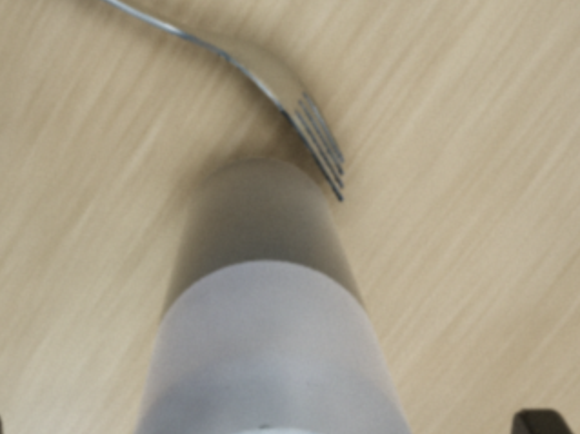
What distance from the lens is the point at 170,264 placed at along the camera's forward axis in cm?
26.1

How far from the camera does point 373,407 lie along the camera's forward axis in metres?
0.120

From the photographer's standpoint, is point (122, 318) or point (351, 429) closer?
point (351, 429)

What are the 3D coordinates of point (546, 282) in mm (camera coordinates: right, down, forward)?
(86, 22, 268)

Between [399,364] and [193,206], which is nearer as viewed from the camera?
[193,206]

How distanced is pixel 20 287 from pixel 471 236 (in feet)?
0.495

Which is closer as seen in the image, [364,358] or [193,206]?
[364,358]

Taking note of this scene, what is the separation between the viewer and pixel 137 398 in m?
0.274

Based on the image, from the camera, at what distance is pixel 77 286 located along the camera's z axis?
0.262 metres

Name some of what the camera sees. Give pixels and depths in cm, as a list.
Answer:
- steel fork [273, 77]: 23.0 cm

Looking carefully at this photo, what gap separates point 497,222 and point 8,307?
0.543ft

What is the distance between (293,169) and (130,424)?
0.364 feet

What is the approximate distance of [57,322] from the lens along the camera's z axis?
265mm

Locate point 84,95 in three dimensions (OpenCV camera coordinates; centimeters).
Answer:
(-6.4, -3.8, 24.4)

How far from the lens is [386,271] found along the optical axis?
26.5 cm

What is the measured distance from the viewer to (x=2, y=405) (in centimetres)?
27.3

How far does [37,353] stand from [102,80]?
0.097 m

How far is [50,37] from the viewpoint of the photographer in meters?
0.239
